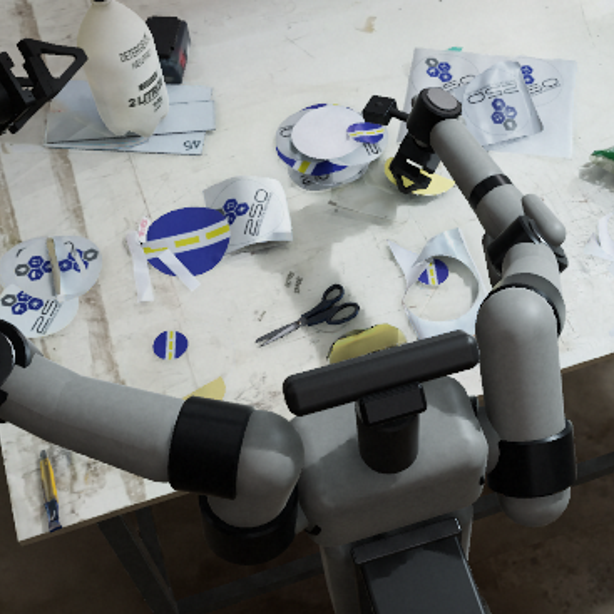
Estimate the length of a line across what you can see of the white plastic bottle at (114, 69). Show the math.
True span ≈ 11.2 cm
Endpoints: (87, 77), (157, 58)
Span in pixels = √((157 - 87)² + (77 - 58)²) = 73 px
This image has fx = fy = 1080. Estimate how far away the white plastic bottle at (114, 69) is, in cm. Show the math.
Distance from the camera = focal length · true span / span in pixels = 1080 · 11.2 / 73 = 165.7 cm
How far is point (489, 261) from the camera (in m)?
1.376
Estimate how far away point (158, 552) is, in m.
2.165
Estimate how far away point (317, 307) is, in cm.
163.4
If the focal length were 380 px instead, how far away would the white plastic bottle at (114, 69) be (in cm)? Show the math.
Distance from the camera = focal length · true span / span in pixels = 380 · 11.2 / 73 = 58.3 cm
